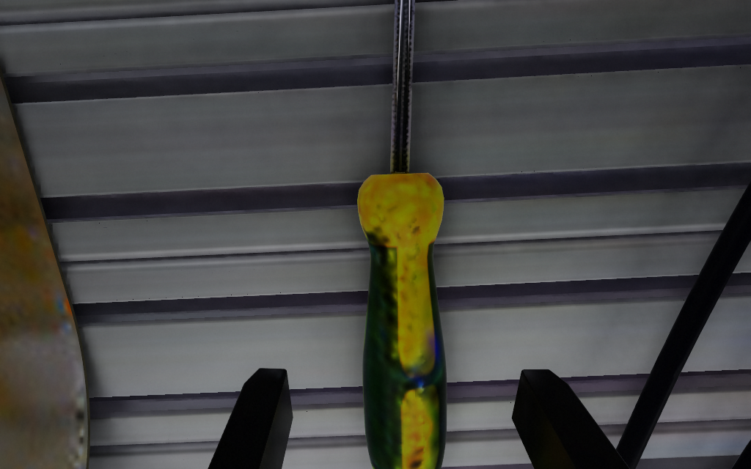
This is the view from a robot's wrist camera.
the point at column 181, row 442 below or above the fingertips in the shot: below
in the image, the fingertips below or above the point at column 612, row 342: below
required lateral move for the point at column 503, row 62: right
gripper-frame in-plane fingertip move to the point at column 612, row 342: right 84 millimeters, then down 15 millimeters
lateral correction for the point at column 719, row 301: right 121 millimeters
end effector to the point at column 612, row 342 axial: 37 millimeters
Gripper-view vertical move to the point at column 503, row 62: up
